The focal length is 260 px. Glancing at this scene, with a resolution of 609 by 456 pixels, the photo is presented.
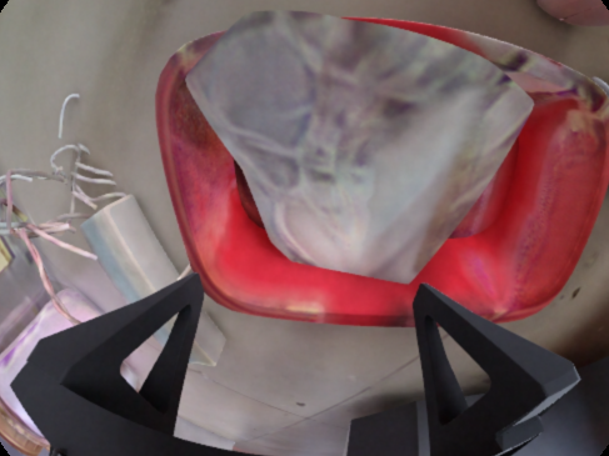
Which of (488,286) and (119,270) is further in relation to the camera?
(119,270)

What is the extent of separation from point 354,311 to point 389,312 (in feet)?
0.058

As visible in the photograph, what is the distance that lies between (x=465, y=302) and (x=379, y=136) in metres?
0.096

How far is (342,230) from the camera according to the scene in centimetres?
12.4

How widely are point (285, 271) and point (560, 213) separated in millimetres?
158

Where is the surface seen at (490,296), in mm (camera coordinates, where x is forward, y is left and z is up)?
(110, -101, -37)

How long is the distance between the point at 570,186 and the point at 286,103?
141 mm

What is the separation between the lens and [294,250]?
0.471ft

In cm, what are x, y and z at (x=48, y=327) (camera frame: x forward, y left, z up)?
(22.4, 38.1, -14.9)

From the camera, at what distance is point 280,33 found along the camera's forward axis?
0.060 meters

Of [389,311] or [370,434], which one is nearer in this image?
[389,311]

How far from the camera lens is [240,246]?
152 millimetres

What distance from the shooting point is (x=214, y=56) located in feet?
0.244

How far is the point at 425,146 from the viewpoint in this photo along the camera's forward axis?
8.3 cm

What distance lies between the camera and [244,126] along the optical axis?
0.097 m

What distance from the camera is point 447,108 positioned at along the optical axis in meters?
0.068

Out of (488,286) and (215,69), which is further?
(488,286)
